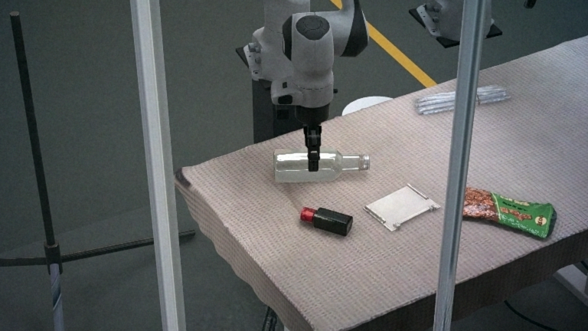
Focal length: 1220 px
1. closer one? the light stand located at column 52, row 260 / the clear bottle located at column 287, row 169
the clear bottle
2. Camera distance of pixel column 266, row 270?
246 centimetres
3. What's the spatial distance between the clear bottle located at column 287, row 169 and the black bottle located at column 344, row 221?
21 centimetres
4. Please compute the straight-line distance between the white plastic tray located at column 400, row 211 and the light stand located at column 52, row 260.
108 centimetres
5. How far is pixel column 508, row 247 from me, looking through this camera?
251 centimetres
